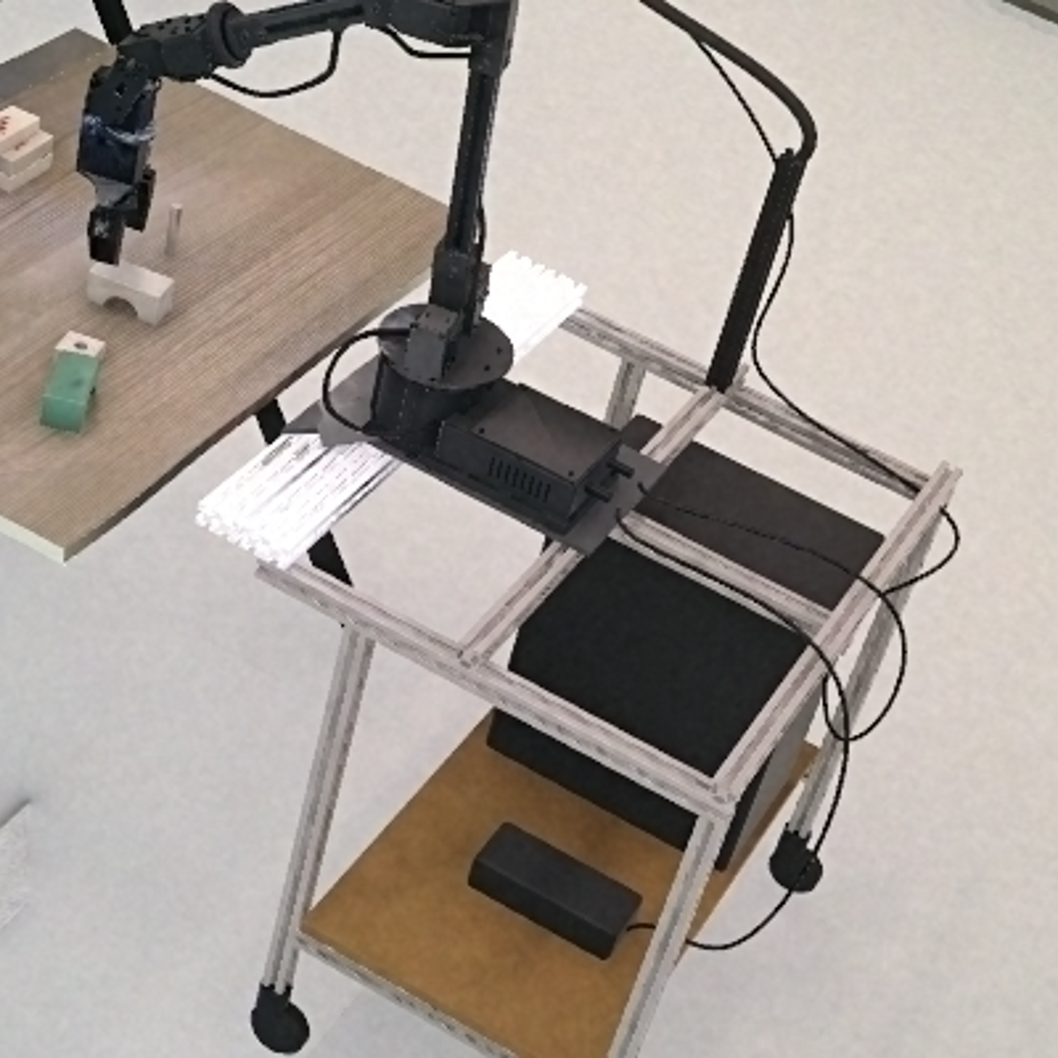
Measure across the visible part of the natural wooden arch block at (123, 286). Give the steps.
True span: about 7.0 cm
Edges: (87, 273), (171, 305)
Apparent span = sqrt((171 - 87)^2 + (305 - 273)^2) = 90 px
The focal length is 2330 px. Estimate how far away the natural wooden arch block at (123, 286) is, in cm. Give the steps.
Distance from the camera = focal length * true span / apparent span = 2330 * 7.0 / 90 = 181.2 cm
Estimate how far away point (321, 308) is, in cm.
194.9
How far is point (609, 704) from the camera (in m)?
2.029
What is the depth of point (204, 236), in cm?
199.0
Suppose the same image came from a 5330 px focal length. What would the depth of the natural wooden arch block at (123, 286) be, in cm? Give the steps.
Distance from the camera = focal length * true span / apparent span = 5330 * 7.0 / 90 = 414.6 cm
